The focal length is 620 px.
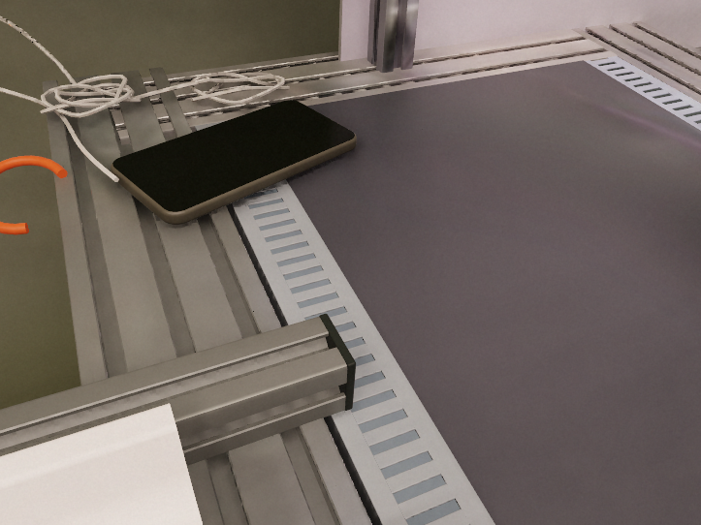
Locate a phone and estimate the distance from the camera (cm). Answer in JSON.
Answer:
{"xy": [232, 173], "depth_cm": 36.9}

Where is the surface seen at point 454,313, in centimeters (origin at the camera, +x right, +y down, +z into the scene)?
(5.2, 2.5, 30.6)

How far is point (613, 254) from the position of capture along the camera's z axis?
0.347 metres

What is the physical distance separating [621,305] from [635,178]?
130mm

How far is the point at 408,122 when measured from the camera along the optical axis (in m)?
0.453

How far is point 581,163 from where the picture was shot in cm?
41.9

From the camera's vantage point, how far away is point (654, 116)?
0.476 m

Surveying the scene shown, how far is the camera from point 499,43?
575mm

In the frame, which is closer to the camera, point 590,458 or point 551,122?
point 590,458

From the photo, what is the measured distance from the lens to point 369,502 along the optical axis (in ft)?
0.764

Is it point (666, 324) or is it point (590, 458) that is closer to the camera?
point (590, 458)

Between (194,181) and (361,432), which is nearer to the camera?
(361,432)

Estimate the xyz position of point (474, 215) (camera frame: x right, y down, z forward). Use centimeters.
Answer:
(7.4, -2.8, 36.9)

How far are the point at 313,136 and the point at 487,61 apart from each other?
0.705ft

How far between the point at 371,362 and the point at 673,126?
1.091 feet

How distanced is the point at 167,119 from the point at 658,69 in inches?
16.75

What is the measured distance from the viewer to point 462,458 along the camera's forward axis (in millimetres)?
245

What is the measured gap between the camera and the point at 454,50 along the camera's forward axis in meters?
0.557
